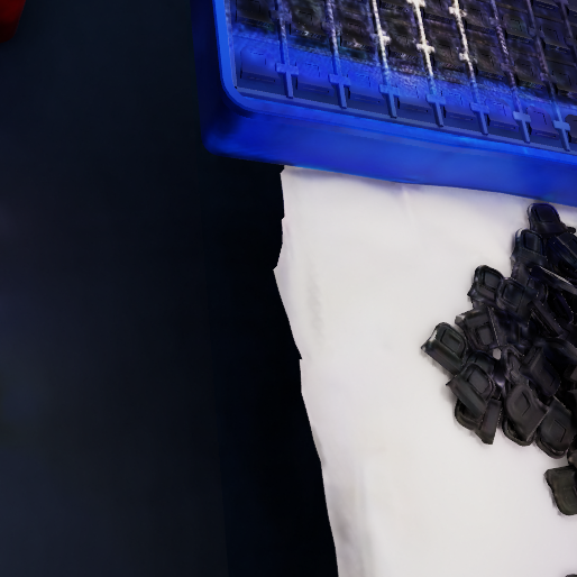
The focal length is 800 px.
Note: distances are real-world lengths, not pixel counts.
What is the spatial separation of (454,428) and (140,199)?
1047mm

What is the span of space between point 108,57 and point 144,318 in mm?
603

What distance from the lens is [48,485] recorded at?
1.355 m

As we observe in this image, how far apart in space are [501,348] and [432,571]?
0.236m

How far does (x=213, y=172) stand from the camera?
5.721ft

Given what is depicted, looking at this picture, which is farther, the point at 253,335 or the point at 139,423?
the point at 253,335

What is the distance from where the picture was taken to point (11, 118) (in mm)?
1583

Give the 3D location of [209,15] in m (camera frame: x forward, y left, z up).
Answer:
(0.740, 0.073, 0.253)

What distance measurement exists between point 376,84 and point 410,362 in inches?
12.24

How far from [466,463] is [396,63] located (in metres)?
0.442

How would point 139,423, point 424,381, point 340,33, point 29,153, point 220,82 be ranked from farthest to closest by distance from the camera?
point 29,153, point 139,423, point 340,33, point 424,381, point 220,82

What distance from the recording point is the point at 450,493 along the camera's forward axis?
721 mm

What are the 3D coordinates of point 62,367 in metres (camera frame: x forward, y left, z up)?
(1.440, 0.407, -0.142)

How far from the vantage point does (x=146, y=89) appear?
1.749 metres

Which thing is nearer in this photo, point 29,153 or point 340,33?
point 340,33

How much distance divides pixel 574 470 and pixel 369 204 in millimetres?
322

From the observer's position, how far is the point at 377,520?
0.681 meters

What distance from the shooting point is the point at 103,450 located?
1416 millimetres

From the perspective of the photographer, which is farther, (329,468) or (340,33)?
(340,33)

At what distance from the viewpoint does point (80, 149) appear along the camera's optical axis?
162.2 centimetres

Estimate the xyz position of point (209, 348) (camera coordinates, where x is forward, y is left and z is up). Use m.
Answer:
(1.578, 0.156, -0.118)

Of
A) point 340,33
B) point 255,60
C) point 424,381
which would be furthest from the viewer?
point 340,33

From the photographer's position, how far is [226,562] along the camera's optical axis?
4.707 feet
